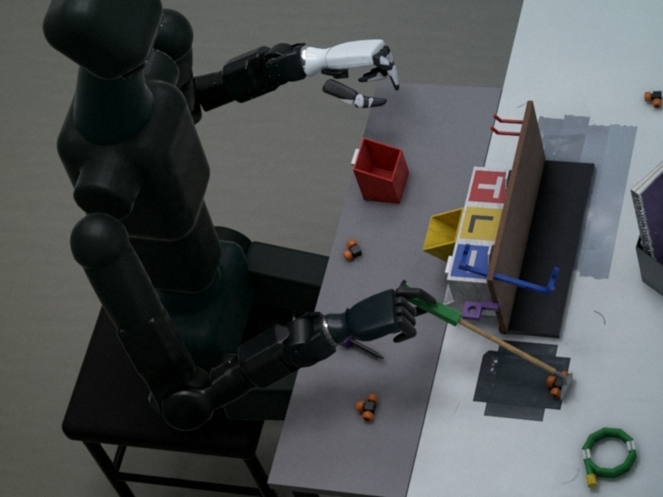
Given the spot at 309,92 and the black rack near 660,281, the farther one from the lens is the spot at 309,92.
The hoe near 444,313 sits 11.2 ft from the camera.
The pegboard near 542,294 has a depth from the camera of 11.6 ft.
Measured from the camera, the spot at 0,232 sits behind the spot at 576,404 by 4.8 ft.
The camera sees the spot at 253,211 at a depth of 15.6 ft.
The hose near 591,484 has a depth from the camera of 10.9 ft.
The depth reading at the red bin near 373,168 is 12.4 ft.
